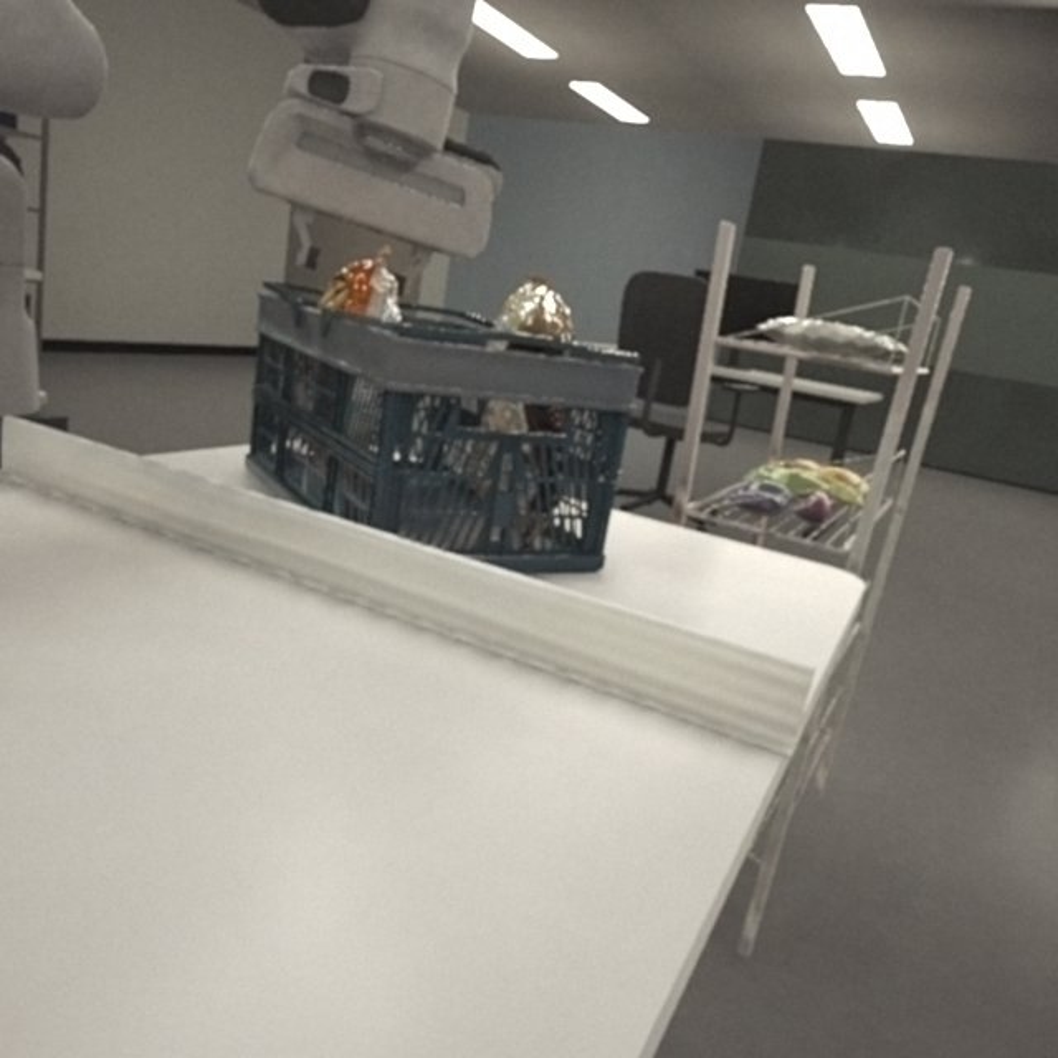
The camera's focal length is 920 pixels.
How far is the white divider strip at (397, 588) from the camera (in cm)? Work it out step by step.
Real size ≈ 4.6 cm
Edge pixels: (388, 616), (413, 542)
Apparent size = √((413 - 388)² + (616 - 542)²) = 78 px
Distance = focal length · real size / apparent size = 920 · 4.6 / 78 = 54.3 cm
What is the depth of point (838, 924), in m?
1.572
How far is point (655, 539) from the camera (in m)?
0.839
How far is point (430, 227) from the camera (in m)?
0.778
